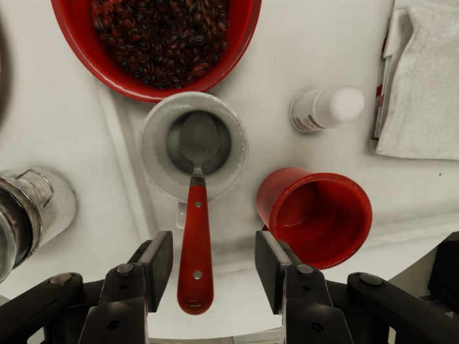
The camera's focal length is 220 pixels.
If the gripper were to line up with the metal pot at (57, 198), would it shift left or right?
left

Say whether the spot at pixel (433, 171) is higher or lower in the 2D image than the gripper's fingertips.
Higher

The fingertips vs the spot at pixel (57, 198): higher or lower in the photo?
Lower

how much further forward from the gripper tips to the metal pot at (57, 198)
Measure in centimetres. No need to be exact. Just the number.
11

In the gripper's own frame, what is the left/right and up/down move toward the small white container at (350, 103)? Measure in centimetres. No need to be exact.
11 right; 9 up

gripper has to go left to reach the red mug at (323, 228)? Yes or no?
No

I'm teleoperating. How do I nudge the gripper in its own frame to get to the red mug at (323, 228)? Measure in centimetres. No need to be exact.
12 right; 3 down; 11 forward

